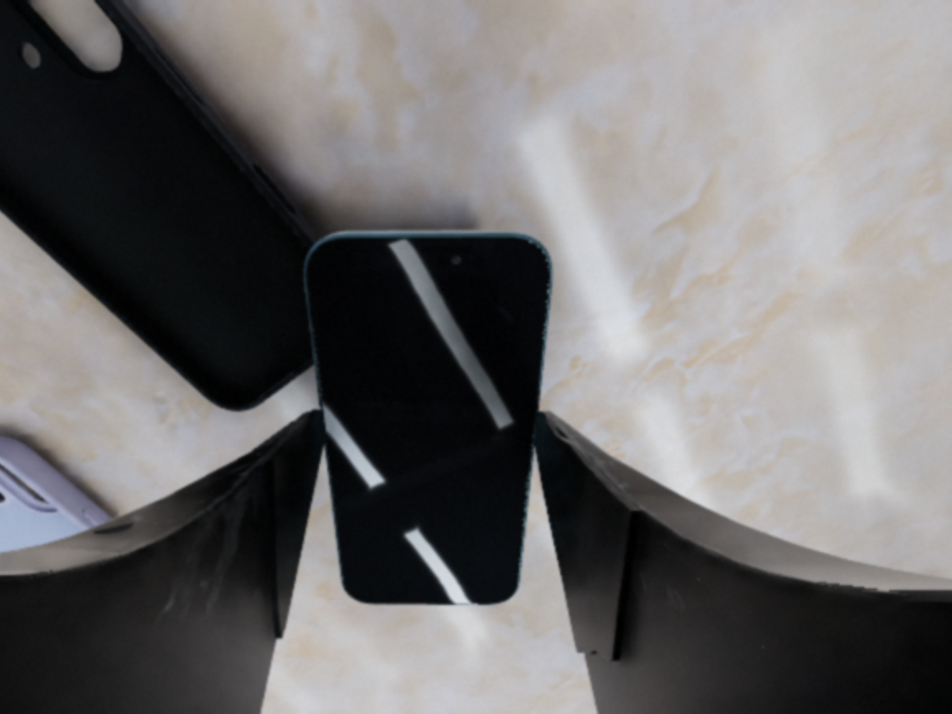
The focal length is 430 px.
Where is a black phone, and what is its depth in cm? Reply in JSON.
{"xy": [453, 308], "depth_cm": 12.4}
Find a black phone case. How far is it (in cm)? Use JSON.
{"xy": [134, 209], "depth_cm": 14.8}
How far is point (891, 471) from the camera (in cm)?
20.5
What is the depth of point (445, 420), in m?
0.139
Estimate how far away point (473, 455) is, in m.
0.145
